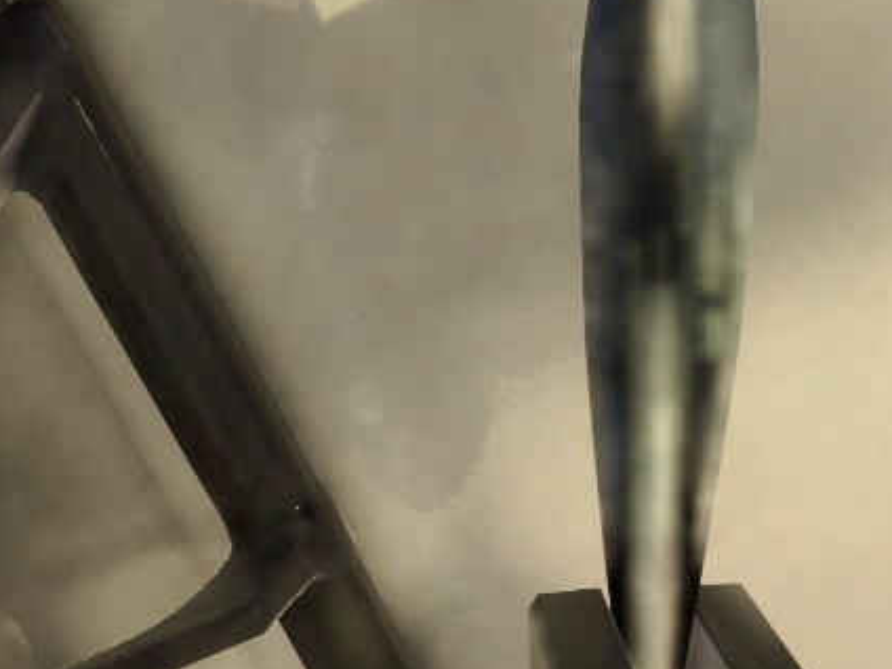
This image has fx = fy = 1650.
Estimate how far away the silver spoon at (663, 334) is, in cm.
13.8
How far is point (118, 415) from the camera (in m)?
0.338
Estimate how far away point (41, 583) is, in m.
0.353
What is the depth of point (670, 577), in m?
0.158
